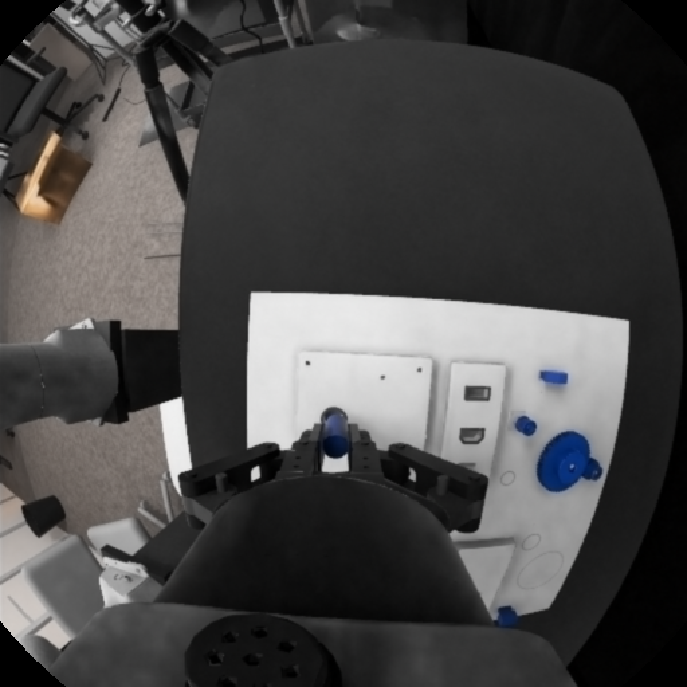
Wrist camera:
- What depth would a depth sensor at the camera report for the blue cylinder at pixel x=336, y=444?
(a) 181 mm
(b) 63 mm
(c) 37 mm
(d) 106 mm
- a
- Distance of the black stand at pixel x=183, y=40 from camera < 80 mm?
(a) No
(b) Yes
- a
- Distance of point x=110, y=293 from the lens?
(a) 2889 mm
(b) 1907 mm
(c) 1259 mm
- c
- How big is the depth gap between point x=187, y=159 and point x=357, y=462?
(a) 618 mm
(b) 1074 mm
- b
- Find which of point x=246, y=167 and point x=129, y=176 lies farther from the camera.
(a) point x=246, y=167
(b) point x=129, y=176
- b
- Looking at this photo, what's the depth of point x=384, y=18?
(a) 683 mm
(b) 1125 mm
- a
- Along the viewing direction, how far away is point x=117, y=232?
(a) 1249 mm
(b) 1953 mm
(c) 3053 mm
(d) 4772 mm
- a
